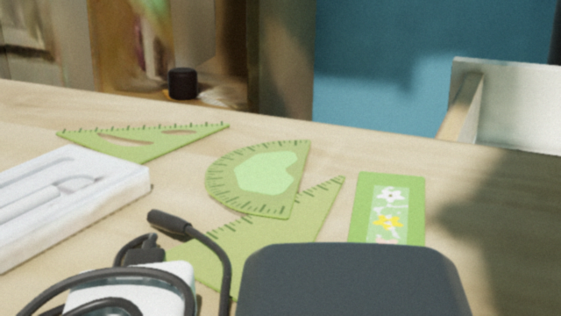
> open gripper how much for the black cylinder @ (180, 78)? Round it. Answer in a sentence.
To fit around the black cylinder @ (180, 78), the fingers should spread 7 cm.
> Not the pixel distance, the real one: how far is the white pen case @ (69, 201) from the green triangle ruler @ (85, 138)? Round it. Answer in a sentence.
Taking depth into account, the white pen case @ (69, 201) and the green triangle ruler @ (85, 138) are 10 cm apart.
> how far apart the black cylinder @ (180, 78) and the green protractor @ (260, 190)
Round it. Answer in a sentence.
The distance separating the black cylinder @ (180, 78) and the green protractor @ (260, 190) is roughly 127 cm.
